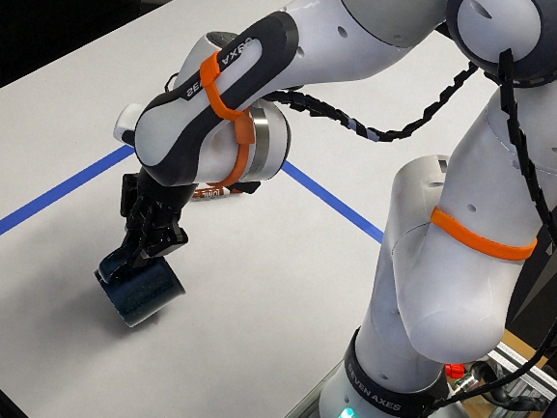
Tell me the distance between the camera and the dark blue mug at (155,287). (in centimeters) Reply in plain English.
By my estimate, the dark blue mug at (155,287) is 132.0cm from the camera.
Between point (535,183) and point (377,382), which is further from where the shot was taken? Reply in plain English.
Of point (377,382) and point (535,183), the one with the larger depth is point (377,382).
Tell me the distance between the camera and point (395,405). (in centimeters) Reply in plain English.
By my estimate, point (395,405) is 116.3cm from the camera.
